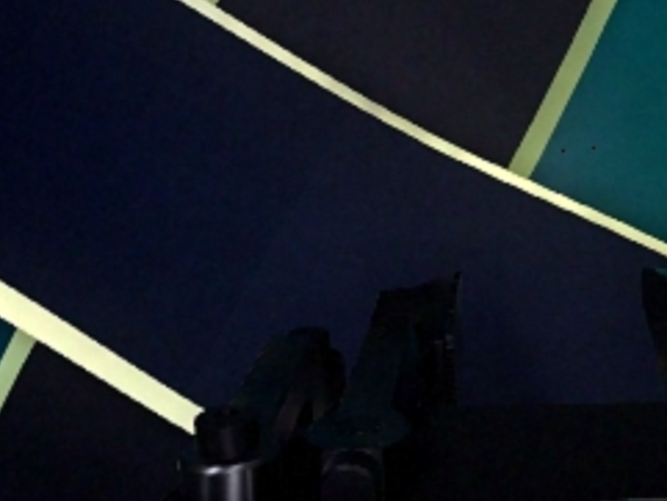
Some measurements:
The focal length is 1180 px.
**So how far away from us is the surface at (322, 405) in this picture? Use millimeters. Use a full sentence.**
From where the picture was taken, the surface at (322, 405) is about 160 millimeters away.

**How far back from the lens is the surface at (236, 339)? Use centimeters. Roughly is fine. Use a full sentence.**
The estimated depth of the surface at (236, 339) from the camera is 28 centimeters.

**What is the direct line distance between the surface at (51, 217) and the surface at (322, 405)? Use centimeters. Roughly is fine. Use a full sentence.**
The surface at (51, 217) and the surface at (322, 405) are 14 centimeters apart.

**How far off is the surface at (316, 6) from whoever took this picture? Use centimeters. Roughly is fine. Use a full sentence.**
The z-distance from the camera to the surface at (316, 6) is 28 centimeters.

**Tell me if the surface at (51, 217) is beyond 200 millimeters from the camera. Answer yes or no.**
Yes.

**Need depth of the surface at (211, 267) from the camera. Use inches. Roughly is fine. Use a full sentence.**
The surface at (211, 267) sits 11 inches from the camera.

